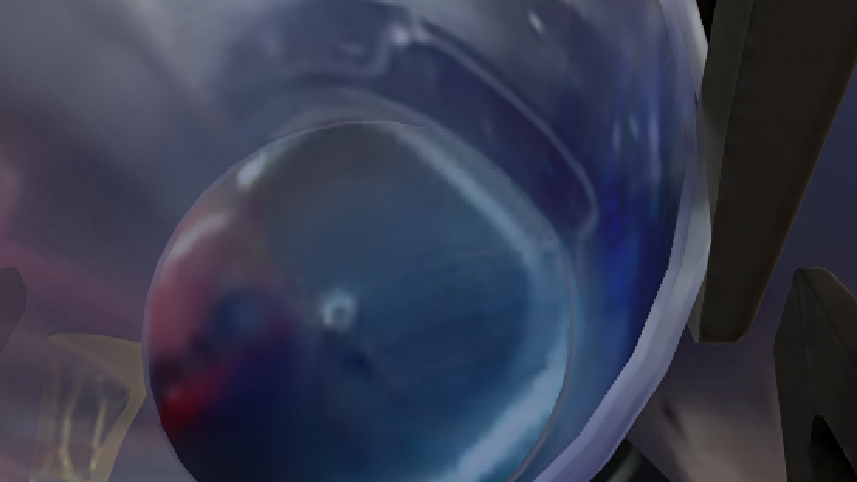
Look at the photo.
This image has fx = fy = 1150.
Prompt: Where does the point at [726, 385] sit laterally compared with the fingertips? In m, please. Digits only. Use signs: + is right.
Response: 0.055

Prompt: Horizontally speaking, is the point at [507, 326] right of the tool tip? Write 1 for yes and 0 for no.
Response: 1

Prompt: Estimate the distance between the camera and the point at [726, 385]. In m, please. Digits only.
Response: 0.217

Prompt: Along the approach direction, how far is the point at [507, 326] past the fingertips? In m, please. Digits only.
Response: 0.008

